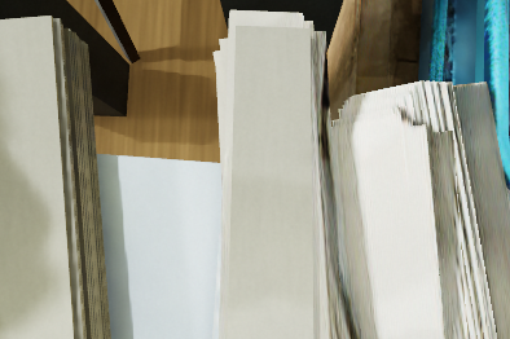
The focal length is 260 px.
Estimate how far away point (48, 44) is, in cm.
14.7
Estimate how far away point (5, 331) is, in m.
0.136
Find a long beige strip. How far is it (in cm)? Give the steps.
Location: (284, 238)
Edge pixels: (229, 265), (312, 265)
Size in the image = 312 - 229 = 83 px
True size ~ 4.5 cm
Distance = focal length * true size / size in the image = 260 * 4.5 / 83 = 14.1 cm
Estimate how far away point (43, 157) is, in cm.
14.3
